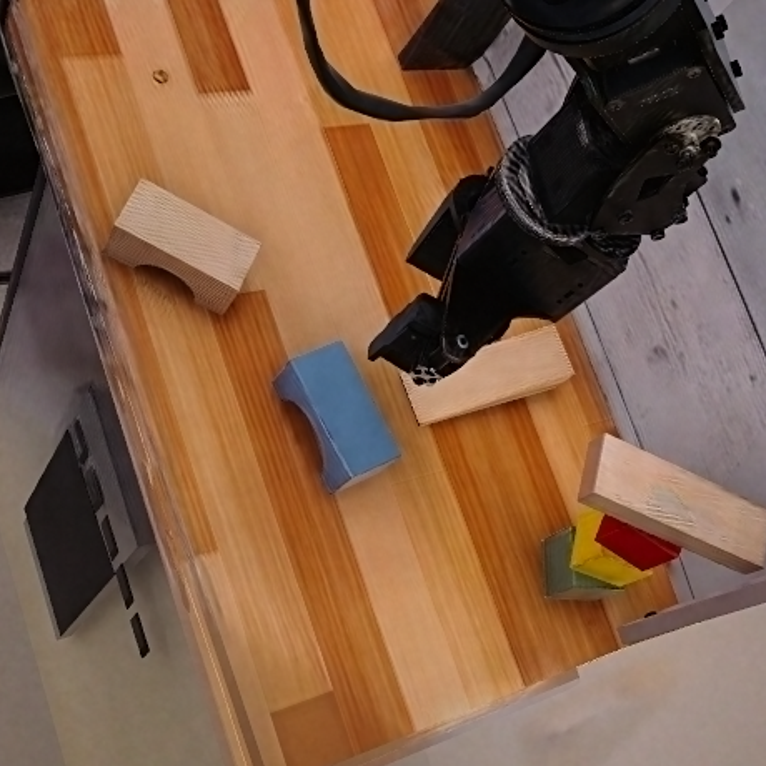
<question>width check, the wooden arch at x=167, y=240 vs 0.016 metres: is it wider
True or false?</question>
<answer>true</answer>
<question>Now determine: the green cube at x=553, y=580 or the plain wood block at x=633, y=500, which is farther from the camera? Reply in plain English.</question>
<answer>Probably the green cube.</answer>
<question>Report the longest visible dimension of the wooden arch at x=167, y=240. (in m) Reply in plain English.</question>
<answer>I'd put the wooden arch at x=167, y=240 at 0.061 metres.</answer>
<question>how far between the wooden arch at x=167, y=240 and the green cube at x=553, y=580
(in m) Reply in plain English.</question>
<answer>It comes to 0.242 metres.</answer>
